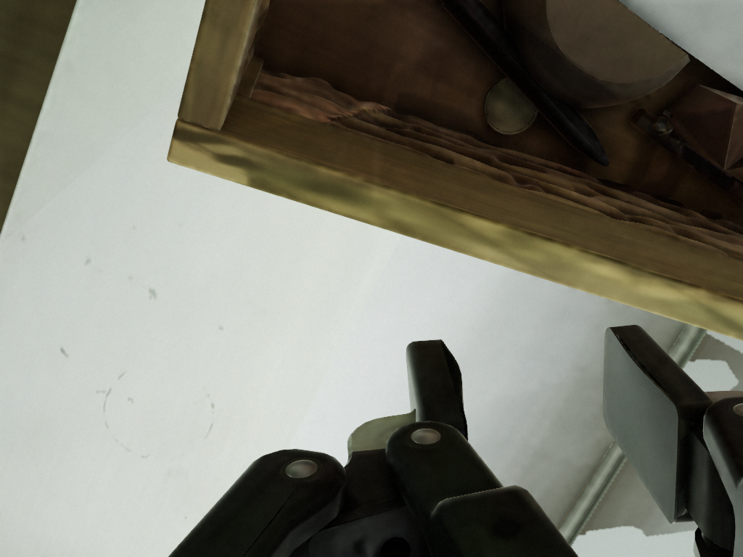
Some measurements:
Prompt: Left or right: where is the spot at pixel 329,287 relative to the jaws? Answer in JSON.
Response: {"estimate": "left"}

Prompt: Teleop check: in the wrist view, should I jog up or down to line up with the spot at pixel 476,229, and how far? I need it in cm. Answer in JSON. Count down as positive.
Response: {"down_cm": -2.0}

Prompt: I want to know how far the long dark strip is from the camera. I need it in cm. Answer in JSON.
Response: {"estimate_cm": 28.1}

